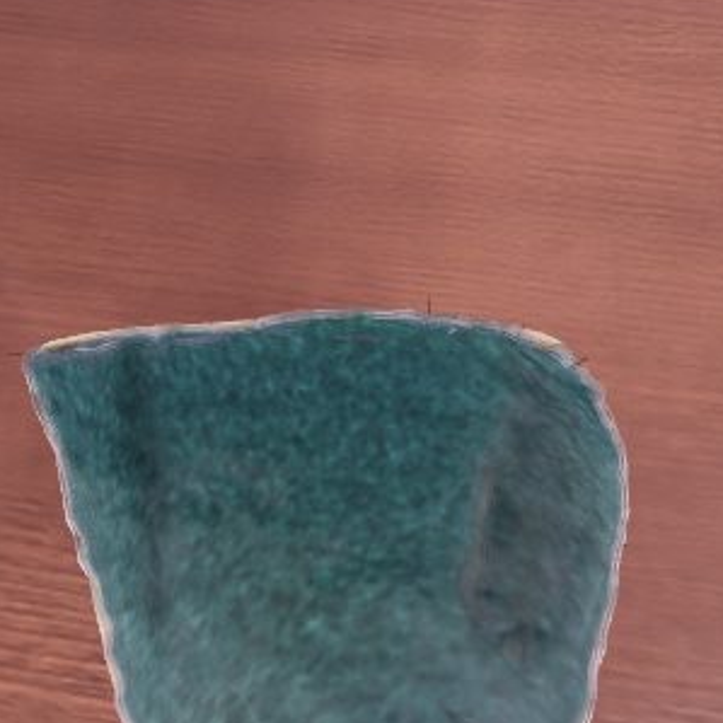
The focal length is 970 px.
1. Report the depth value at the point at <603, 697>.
~18.0 cm
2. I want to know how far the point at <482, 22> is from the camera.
~20.8 cm
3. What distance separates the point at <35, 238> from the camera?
~19.5 cm
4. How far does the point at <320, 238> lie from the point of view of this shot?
~19.7 cm
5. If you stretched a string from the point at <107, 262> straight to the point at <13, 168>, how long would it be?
~2.8 cm
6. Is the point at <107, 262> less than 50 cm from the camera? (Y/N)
Y
